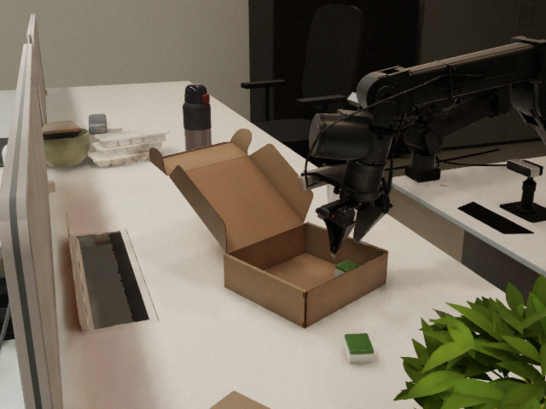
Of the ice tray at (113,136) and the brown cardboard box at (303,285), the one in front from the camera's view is the brown cardboard box.
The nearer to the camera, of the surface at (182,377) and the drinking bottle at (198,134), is the surface at (182,377).
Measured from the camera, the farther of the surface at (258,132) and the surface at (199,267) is the surface at (258,132).
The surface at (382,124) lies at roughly 0.84 meters from the camera.
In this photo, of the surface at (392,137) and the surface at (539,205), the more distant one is the surface at (539,205).
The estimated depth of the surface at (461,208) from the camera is 1.37 meters.
